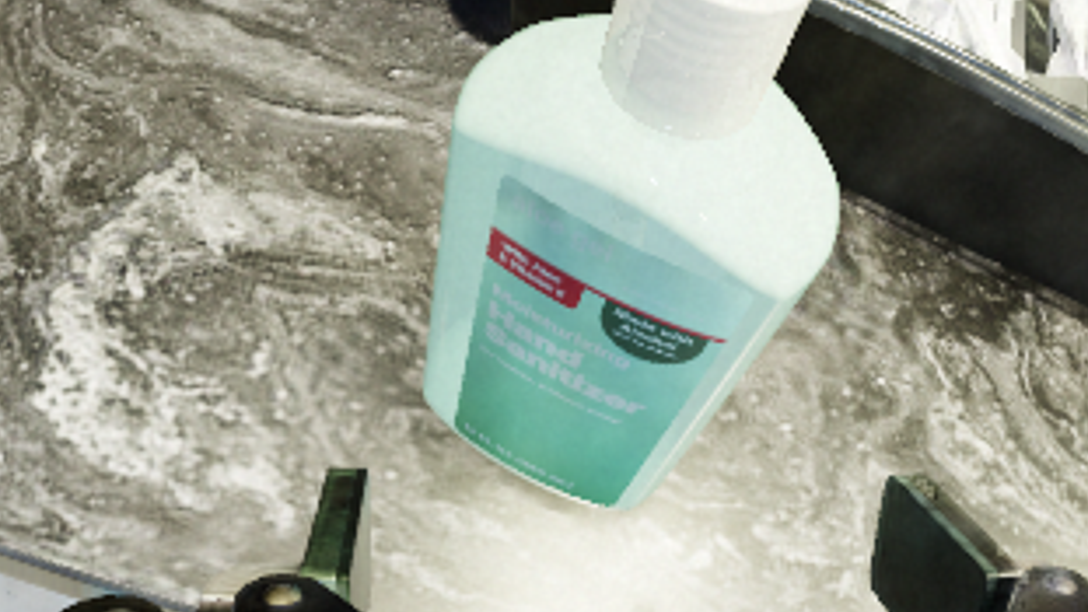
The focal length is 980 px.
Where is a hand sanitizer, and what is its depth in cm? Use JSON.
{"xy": [631, 236], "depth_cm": 15.7}
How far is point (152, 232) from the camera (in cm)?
29.6
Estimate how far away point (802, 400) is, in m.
0.292
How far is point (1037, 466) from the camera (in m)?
0.290
